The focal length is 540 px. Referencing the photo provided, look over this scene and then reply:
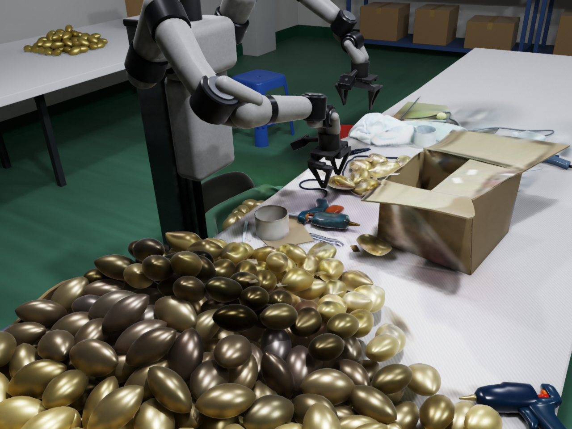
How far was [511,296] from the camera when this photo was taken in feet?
3.79

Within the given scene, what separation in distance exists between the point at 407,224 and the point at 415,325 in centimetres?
28.4

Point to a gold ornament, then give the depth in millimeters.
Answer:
(304, 279), 1015 millimeters

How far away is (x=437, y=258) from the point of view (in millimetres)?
1263

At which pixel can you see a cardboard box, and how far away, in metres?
[434, 193], 1.184 metres

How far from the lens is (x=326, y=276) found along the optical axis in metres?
1.11

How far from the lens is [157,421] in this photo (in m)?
0.70

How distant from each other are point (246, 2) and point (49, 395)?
1044 millimetres

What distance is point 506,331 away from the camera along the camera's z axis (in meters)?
1.06

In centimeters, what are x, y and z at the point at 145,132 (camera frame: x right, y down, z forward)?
(-40.3, -23.6, 153.9)

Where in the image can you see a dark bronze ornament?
[214,288]

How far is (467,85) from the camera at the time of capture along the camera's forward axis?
2.54m

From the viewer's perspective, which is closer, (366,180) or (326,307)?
(326,307)

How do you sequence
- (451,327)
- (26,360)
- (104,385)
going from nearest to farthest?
(104,385) → (26,360) → (451,327)

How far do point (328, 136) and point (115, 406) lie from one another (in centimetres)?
87.4

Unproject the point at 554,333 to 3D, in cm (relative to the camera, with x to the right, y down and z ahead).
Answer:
(52.6, 23.4, 105.0)

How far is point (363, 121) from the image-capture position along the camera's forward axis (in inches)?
79.84

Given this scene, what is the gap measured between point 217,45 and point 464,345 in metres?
0.90

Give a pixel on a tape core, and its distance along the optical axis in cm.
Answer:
[275,218], 143.3 cm

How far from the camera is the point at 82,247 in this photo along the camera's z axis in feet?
8.98

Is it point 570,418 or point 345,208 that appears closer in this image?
point 345,208
